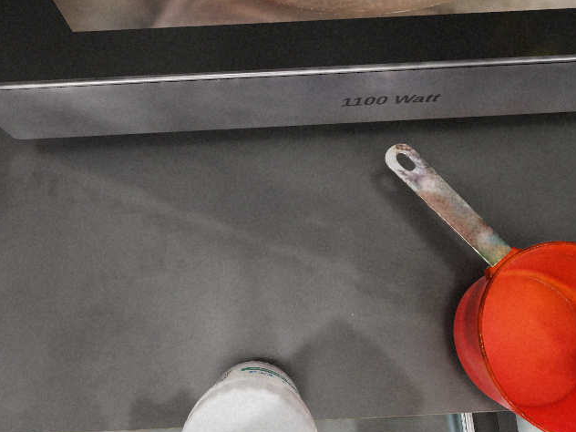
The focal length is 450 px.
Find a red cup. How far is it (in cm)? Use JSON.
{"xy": [566, 369], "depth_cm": 25.5}
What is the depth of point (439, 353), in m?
0.26
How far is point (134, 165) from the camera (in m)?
0.29
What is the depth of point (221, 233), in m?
0.28
